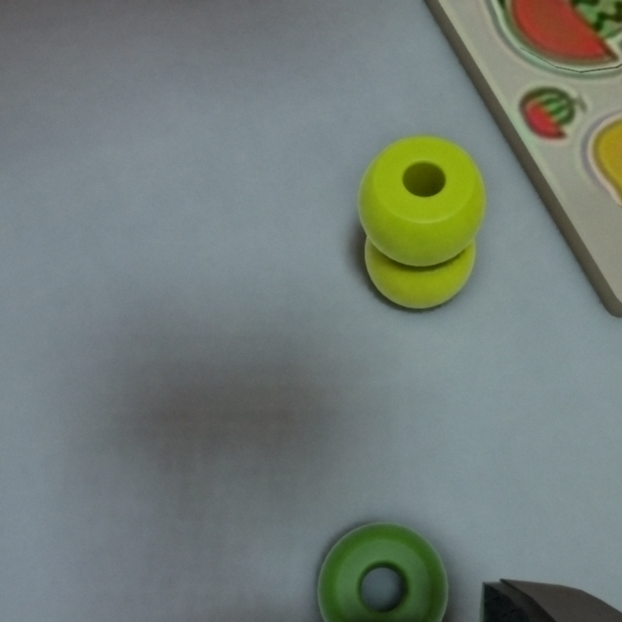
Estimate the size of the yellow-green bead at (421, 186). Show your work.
True size ~ 3.1 cm
Edge pixels: (421, 136), (421, 266)
Apparent size = 266 - 136 = 130 px
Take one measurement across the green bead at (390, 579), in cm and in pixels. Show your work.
True size ~ 2.9 cm
Edge pixels: (318, 584), (446, 576)
Apparent size = sqrt((446 - 318)**2 + (584 - 576)**2) = 128 px
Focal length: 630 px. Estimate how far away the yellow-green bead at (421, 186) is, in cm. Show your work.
Depth = focal length * true size / apparent size = 630 * 3.1 / 130 = 15.0 cm
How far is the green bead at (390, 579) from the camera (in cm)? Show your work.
Depth = focal length * true size / apparent size = 630 * 2.9 / 128 = 14.3 cm
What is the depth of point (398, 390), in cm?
17.3
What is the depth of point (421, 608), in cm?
13.6
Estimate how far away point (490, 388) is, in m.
0.17
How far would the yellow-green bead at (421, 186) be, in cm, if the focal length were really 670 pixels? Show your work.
Depth = focal length * true size / apparent size = 670 * 3.1 / 130 = 16.0 cm
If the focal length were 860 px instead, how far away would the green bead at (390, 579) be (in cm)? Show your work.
Depth = focal length * true size / apparent size = 860 * 2.9 / 128 = 19.5 cm
